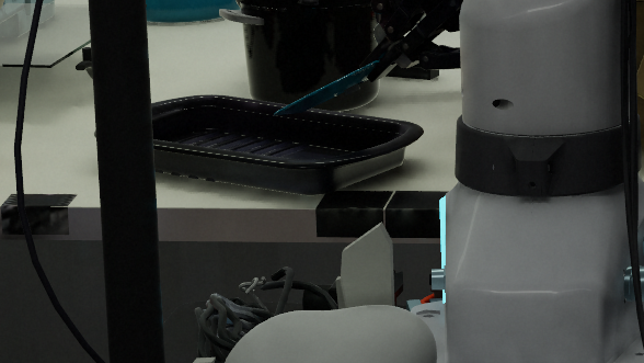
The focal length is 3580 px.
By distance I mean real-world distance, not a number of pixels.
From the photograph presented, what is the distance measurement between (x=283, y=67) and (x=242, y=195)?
249 mm

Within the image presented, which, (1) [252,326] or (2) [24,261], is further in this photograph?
(2) [24,261]

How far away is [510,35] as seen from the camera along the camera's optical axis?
87.82 inches

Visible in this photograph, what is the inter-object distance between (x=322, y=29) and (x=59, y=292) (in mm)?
1101

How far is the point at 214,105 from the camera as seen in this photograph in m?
2.86

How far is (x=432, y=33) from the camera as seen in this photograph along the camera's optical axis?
264.7 cm

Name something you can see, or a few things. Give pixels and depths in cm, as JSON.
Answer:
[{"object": "black grill tray", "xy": [221, 125], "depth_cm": 286.1}]

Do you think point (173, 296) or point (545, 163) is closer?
point (545, 163)

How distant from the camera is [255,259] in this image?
3880 mm

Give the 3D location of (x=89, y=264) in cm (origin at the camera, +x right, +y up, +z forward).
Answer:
(-25.4, -9.1, 391.9)

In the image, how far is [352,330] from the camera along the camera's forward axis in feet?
7.00

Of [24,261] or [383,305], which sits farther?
[24,261]

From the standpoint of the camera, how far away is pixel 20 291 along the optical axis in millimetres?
3937

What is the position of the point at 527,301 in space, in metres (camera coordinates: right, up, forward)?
(0.126, -0.073, 2.195)

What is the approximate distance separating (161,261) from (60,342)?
14.6cm

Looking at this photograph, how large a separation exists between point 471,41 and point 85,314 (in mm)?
1731

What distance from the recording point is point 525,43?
2.23m

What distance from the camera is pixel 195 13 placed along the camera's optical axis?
327.8 cm
